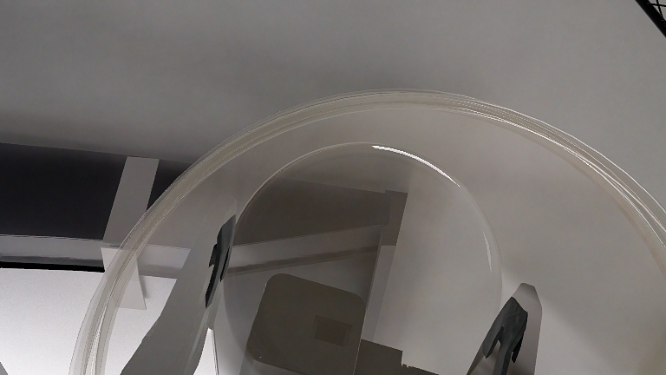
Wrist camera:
In terms of distance from the camera, does pixel (225, 238) exceed the black wire rack at (659, 23)? Yes or no?
No
Tell me if pixel (504, 306) is farther away than pixel (28, 229). Yes or no?
No
How far away from the viewer does pixel (56, 211) sit, in millimeters? Leave out the unit.
518
Looking at this photo, what's the depth of pixel (145, 200), in millimeters? Leave out the unit.
529
So how much further back is pixel (643, 4) than pixel (519, 326), then, in millimeters? Leave out the unit.
168
